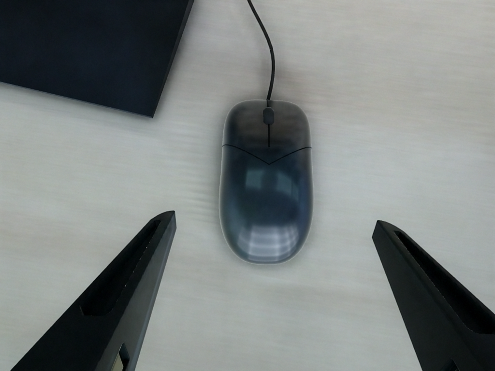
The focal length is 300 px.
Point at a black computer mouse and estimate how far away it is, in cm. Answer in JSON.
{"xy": [264, 181], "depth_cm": 15.1}
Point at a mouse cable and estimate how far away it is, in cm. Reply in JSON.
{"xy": [269, 91], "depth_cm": 19.3}
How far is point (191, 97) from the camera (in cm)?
19.8
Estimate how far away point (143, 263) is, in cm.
9.4
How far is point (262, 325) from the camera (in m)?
0.17
